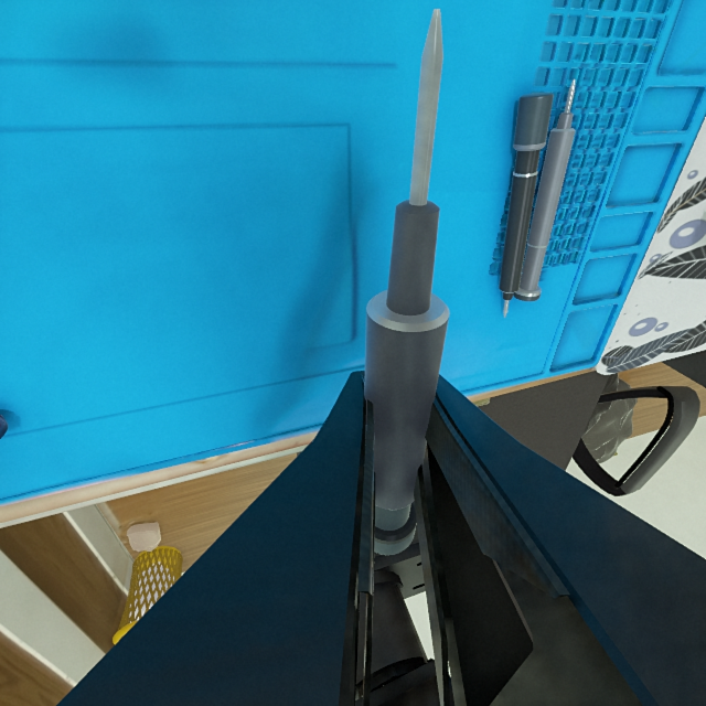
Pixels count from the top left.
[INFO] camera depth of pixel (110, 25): 4.5 inches
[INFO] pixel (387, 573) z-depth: 12.0 inches
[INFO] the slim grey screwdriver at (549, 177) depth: 7.0 inches
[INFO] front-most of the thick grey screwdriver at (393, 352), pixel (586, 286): the thick grey screwdriver at (393, 352)
